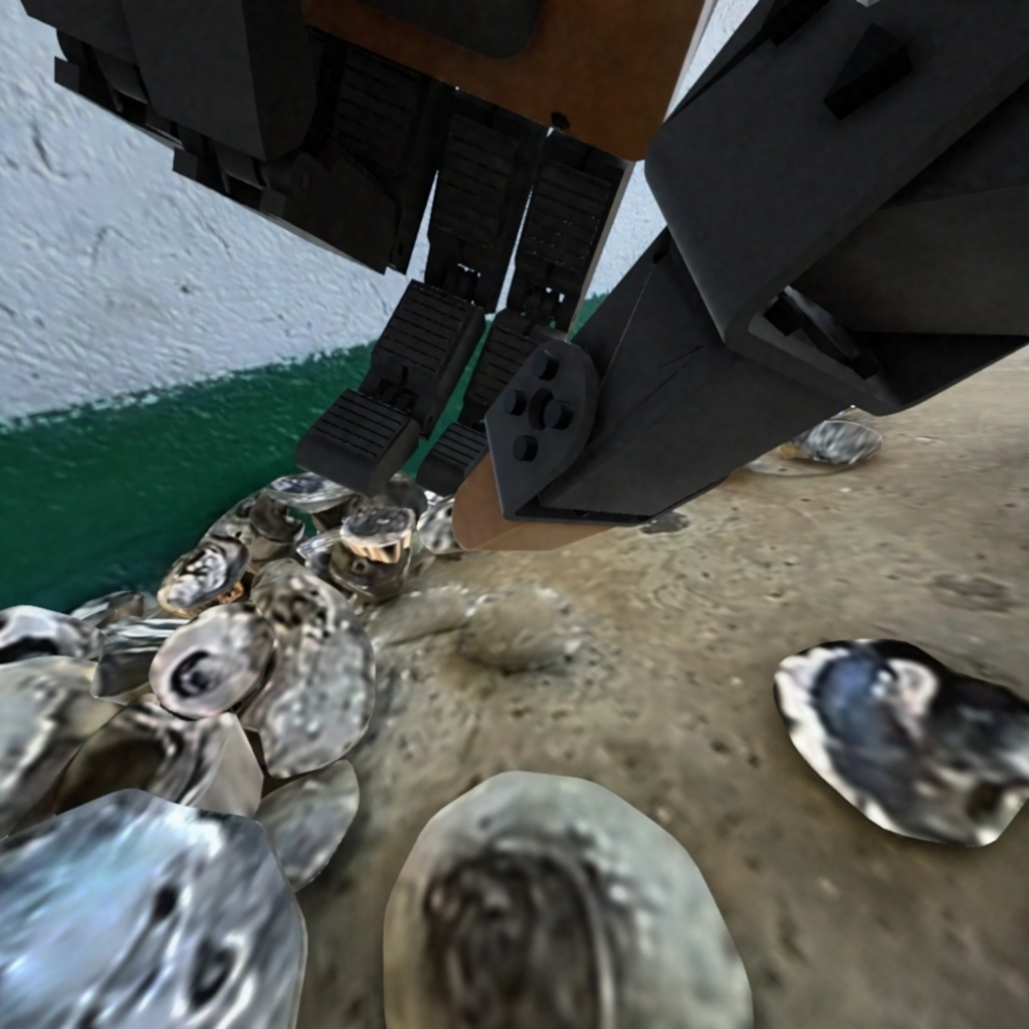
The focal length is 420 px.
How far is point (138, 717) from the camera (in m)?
0.10
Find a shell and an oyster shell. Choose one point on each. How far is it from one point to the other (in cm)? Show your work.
Shell: at (290, 532), depth ≈ 22.9 cm
Oyster shell: at (908, 761), depth ≈ 8.4 cm
Offset in the image plane ≈ 20.5 cm
Depth offset = 22.9 - 8.4 = 14.5 cm
Distance = sqrt(offset in the image plane^2 + depth offset^2) = sqrt(20.5^2 + 14.5^2) = 25.1 cm
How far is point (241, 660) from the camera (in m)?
0.12
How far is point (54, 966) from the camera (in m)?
0.06
